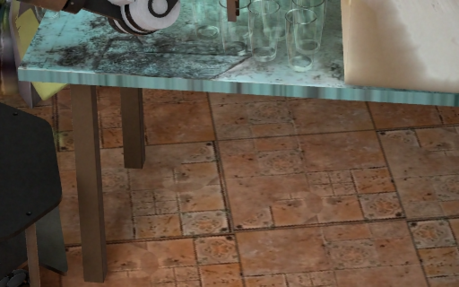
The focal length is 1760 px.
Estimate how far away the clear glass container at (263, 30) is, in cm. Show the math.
True size ~ 5.6 cm
Edge pixels: (249, 30), (278, 30)
Apparent size = 278 - 249 = 29 px
Depth = focal length * true size / apparent size = 1760 * 5.6 / 29 = 339.9 cm
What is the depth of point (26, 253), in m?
3.627
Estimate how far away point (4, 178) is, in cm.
352.2
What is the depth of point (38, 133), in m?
3.668
